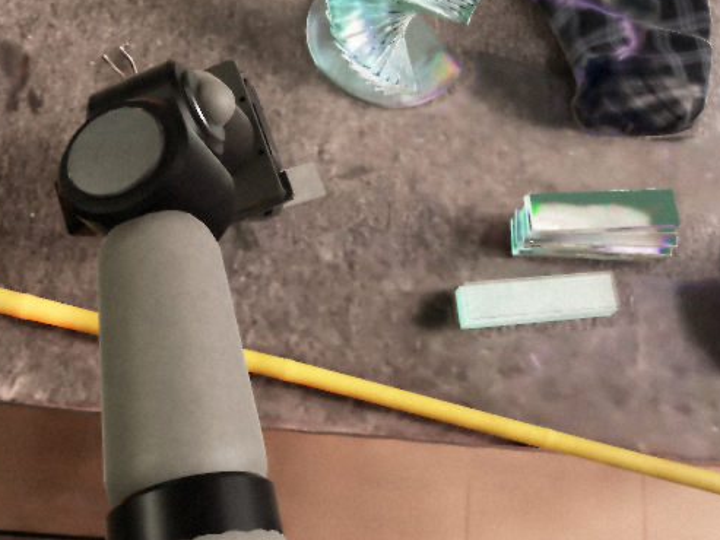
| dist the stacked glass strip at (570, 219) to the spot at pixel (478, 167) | 0.094 meters. |
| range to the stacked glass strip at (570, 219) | 0.629 meters. |
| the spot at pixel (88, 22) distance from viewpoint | 0.691 meters. |
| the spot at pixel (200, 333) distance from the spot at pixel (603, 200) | 0.399 meters. |
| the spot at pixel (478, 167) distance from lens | 0.682 meters. |
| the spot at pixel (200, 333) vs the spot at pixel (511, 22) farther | The spot at pixel (511, 22). |
